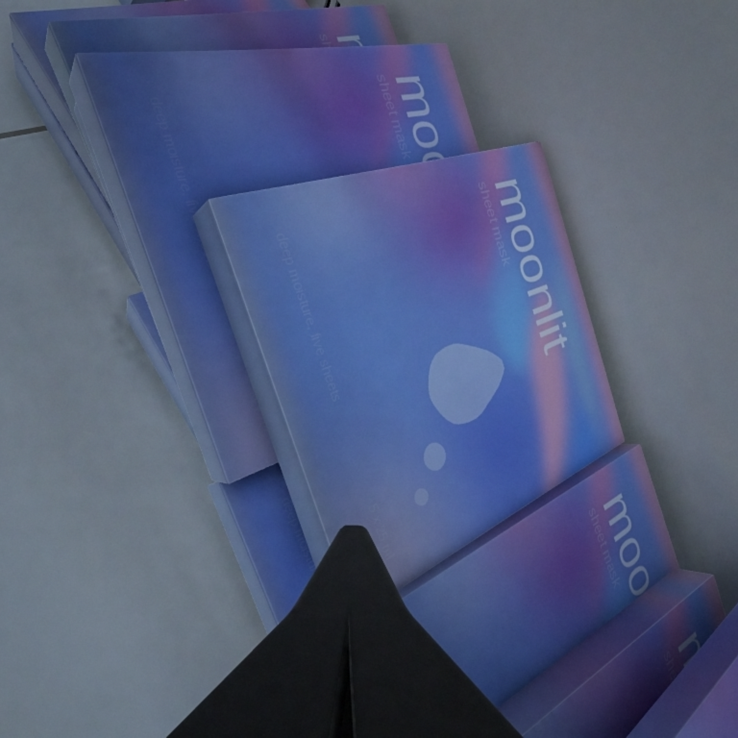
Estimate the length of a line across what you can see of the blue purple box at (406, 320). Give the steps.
Real span ≈ 14.2 cm
Edge pixels: (364, 172), (469, 542)
Span in the image = √((469 − 364)² + (542 − 172)²) = 385 px
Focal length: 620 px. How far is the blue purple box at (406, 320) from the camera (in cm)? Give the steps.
Distance from the camera = focal length × real span ÷ span in the image = 620 × 14.2 ÷ 385 = 22.9 cm
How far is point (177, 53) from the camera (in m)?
0.207
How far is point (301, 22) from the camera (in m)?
0.278
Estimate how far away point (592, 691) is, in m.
0.220
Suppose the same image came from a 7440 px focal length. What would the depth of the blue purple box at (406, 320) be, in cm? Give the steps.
Distance from the camera = focal length × real span ÷ span in the image = 7440 × 14.2 ÷ 385 = 274.4 cm
